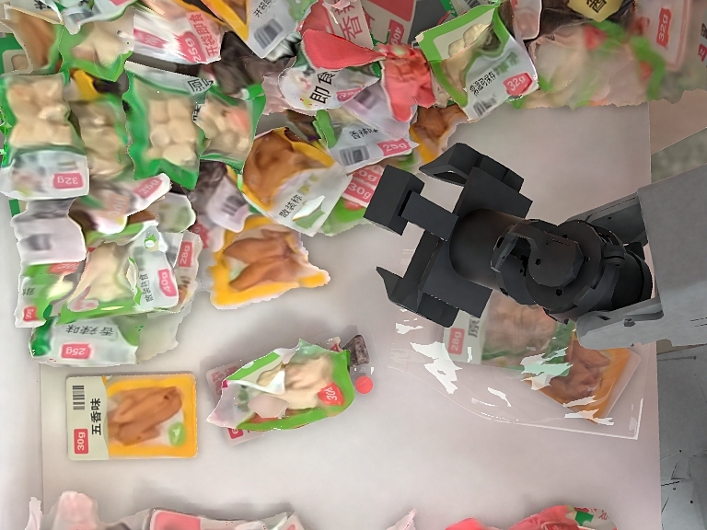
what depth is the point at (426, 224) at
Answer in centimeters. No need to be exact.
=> 74 cm
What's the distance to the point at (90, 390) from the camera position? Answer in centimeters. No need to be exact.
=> 101 cm
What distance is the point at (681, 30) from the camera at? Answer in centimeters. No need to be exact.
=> 98 cm
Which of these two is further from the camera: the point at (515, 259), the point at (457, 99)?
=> The point at (457, 99)
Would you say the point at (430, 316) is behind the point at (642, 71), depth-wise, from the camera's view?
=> No
